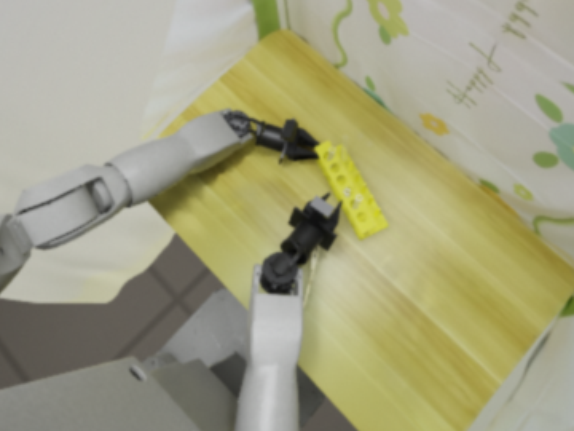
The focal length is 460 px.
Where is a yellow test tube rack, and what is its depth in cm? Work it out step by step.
Position in the image: (367, 222)
Edge pixels: (325, 142), (374, 234)
Size in pixels = √((374 − 325)² + (234 − 142)²) = 104 px
Real size ≈ 24.6 cm
Depth = focal length × real size / size in pixels = 460 × 24.6 / 104 = 108.8 cm
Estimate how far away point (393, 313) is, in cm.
103.2
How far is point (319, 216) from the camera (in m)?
0.85
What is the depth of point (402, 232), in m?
1.08
